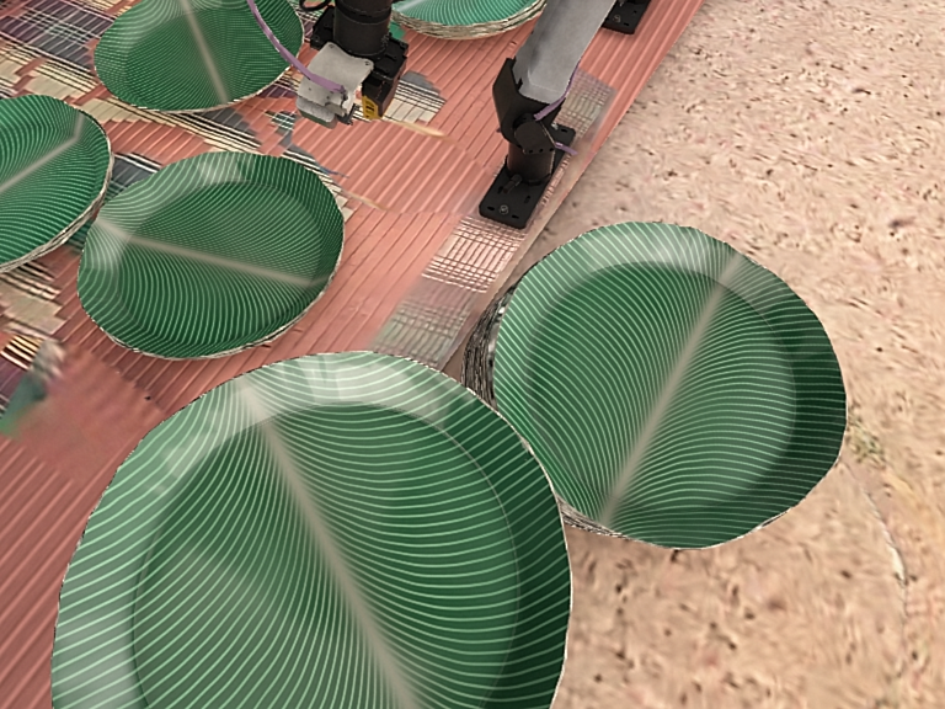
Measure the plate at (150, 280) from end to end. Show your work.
Actual size ≈ 32.3 cm
Edge pixels: (88, 316), (333, 193)
Apparent size = √((333 - 88)² + (316 - 193)²) = 274 px
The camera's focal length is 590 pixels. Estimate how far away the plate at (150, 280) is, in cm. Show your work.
Distance from the camera = focal length · actual size / apparent size = 590 · 32.3 / 274 = 69.6 cm
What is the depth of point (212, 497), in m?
0.419
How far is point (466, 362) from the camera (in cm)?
63.6
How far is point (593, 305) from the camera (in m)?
0.601
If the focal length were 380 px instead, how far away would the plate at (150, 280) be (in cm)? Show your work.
Distance from the camera = focal length · actual size / apparent size = 380 · 32.3 / 274 = 44.8 cm
